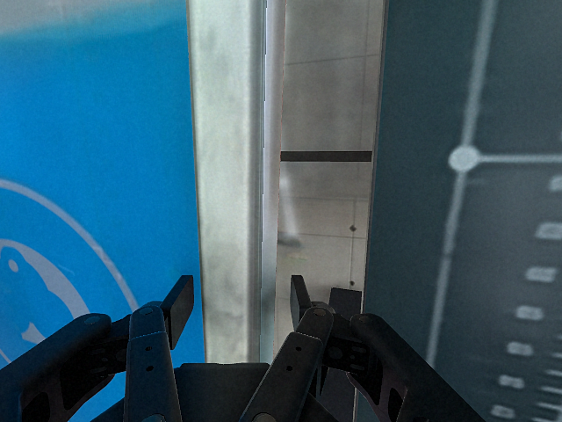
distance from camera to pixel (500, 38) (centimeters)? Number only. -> 10.3
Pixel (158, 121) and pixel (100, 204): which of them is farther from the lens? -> pixel (100, 204)
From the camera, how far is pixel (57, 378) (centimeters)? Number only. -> 8.4
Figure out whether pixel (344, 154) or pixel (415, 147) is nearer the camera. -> pixel (415, 147)
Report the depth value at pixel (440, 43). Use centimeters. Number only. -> 10.8
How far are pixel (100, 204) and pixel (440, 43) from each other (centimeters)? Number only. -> 20.8
